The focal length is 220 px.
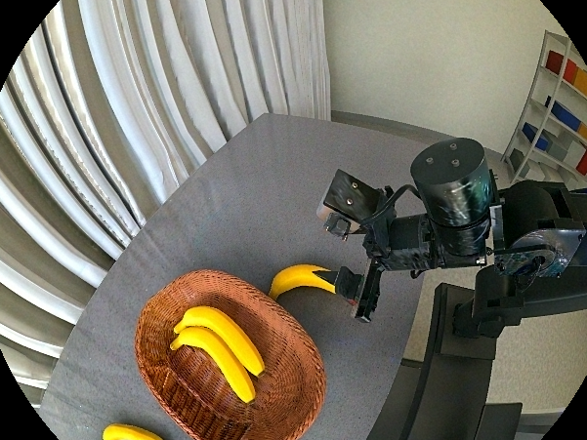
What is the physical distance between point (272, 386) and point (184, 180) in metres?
0.690

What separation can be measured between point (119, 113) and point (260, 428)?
0.773m

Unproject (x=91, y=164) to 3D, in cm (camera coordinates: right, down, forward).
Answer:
(-51.6, -14.1, 39.6)

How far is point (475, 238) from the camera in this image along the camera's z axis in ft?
0.425

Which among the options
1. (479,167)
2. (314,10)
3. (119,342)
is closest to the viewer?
(479,167)

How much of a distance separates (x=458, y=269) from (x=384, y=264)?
4.605 feet

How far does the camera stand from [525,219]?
0.103m

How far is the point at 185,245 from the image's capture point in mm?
536

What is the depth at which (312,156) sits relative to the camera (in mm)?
703

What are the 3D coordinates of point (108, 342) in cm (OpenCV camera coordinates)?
(-46.7, 30.7, 36.9)

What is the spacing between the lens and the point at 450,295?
301 millimetres

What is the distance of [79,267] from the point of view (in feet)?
1.371

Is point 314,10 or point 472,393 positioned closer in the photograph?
point 472,393

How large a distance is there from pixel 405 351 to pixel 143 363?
3.839 feet

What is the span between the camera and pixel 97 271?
0.473m

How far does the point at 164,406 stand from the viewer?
239 mm

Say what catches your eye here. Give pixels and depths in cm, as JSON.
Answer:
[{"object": "yellow banana", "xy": [235, 334], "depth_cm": 35.0}]

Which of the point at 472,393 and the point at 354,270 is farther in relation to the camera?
the point at 354,270
